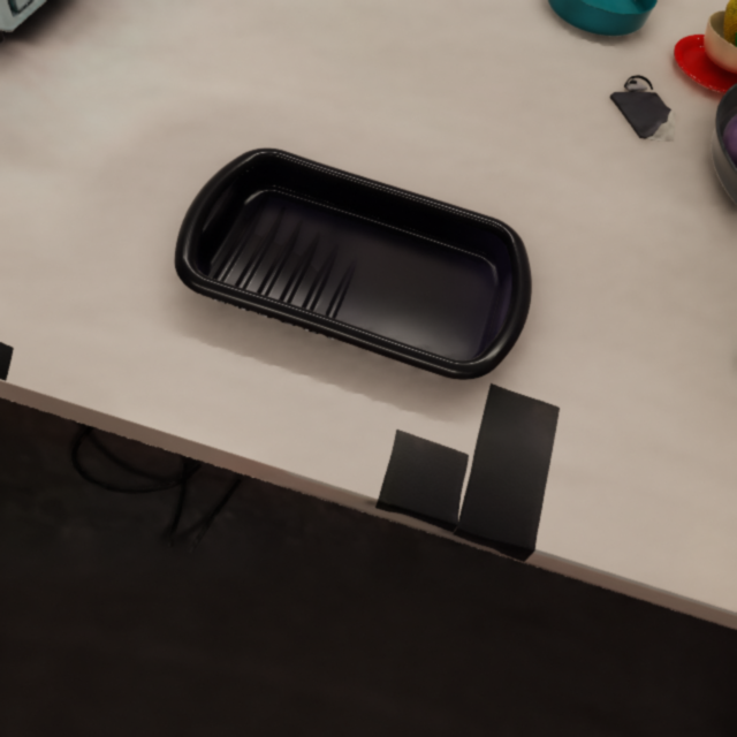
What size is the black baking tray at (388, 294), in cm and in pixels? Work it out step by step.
Real size ≈ 24.6 cm
Edges: (191, 204), (527, 316)
Size in pixels = sqrt((527 - 191)^2 + (316 - 204)^2) = 354 px
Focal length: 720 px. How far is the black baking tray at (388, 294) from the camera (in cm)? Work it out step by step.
Distance from the camera = focal length * real size / size in pixels = 720 * 24.6 / 354 = 50.0 cm
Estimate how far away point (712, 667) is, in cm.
117.7
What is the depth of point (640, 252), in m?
0.58
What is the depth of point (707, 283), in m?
0.57
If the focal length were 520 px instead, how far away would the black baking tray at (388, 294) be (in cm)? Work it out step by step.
Distance from the camera = focal length * real size / size in pixels = 520 * 24.6 / 354 = 36.1 cm
